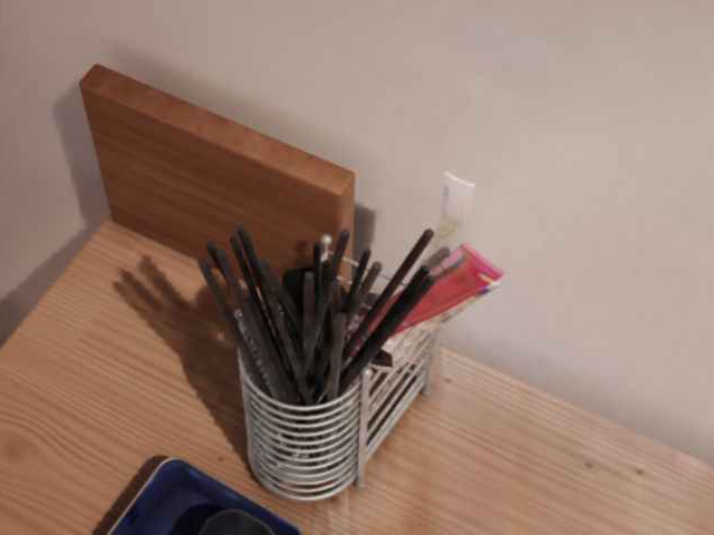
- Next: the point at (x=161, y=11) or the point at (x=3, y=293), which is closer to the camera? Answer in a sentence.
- The nearer one is the point at (x=161, y=11).
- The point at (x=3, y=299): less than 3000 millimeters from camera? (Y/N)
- Y
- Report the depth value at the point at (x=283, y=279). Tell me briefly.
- Roughly 707 millimeters.
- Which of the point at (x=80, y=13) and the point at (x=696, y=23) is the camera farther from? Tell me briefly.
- The point at (x=80, y=13), I'd say.
